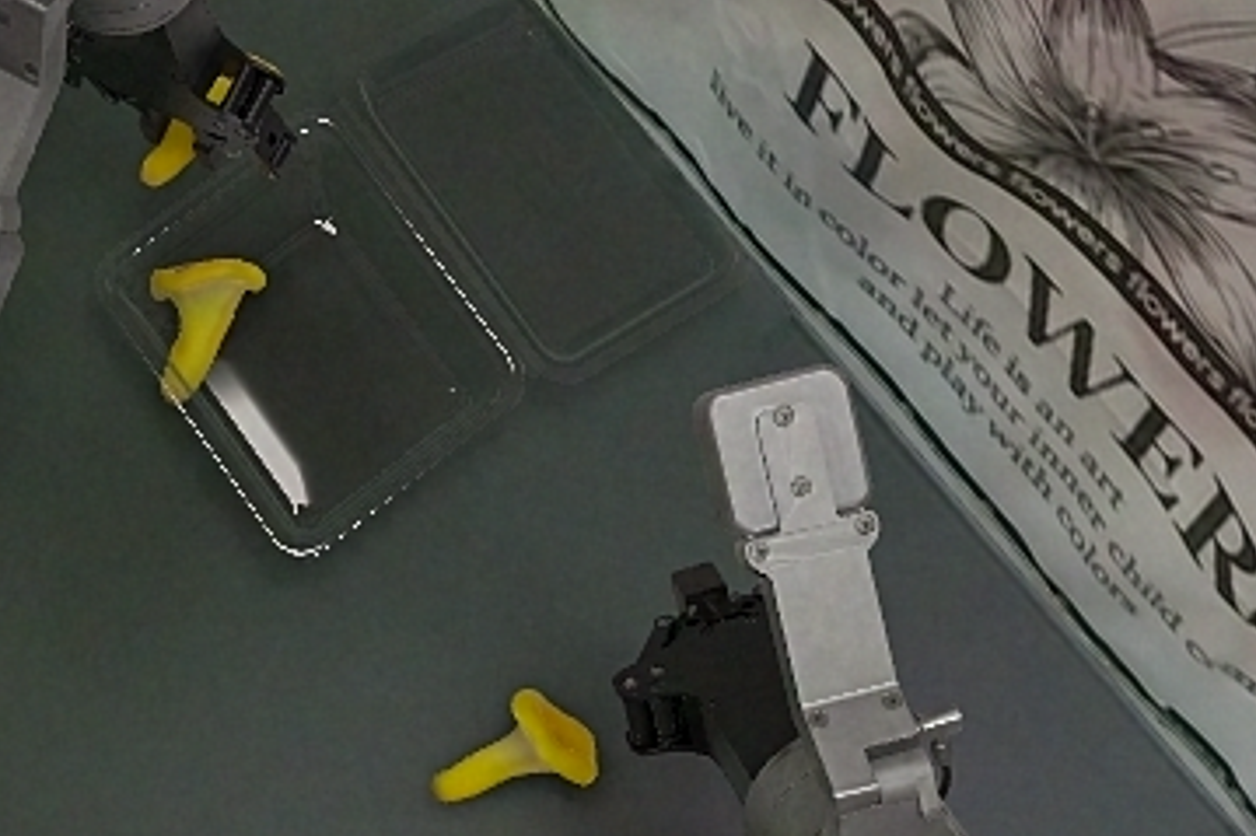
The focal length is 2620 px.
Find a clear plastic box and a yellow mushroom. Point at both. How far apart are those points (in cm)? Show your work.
Clear plastic box: at (453, 215), depth ≈ 108.9 cm
Yellow mushroom: at (530, 750), depth ≈ 103.3 cm
Gap across the image ≈ 22.5 cm
Depth gap = 108.9 - 103.3 = 5.6 cm
Straight-line distance = sqrt(gap across the image^2 + depth gap^2) = sqrt(22.5^2 + 5.6^2) = 23.2 cm
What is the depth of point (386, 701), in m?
1.059
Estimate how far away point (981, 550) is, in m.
1.076
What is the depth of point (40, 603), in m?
1.070
